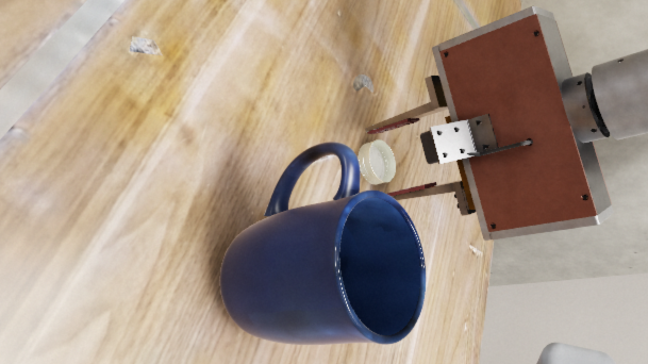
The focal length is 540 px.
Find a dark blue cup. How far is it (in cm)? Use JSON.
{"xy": [281, 282], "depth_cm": 28.9}
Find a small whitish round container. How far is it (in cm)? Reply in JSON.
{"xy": [369, 161], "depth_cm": 46.9}
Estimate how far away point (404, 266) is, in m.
0.33
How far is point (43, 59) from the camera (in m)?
0.29
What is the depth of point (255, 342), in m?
0.35
